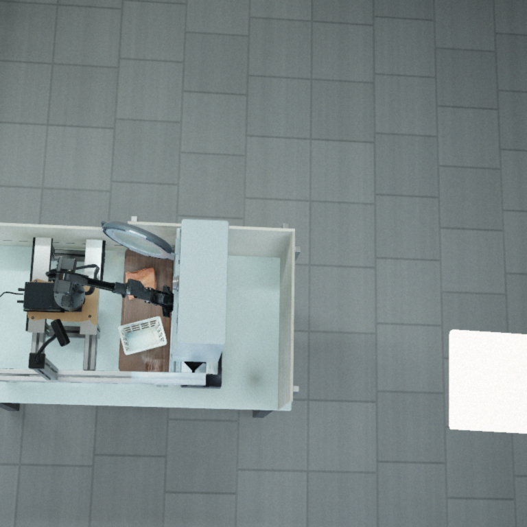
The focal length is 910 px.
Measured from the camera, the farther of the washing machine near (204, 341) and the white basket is the white basket.
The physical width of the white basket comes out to 0.1 m.
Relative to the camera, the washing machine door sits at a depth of 3.0 m.
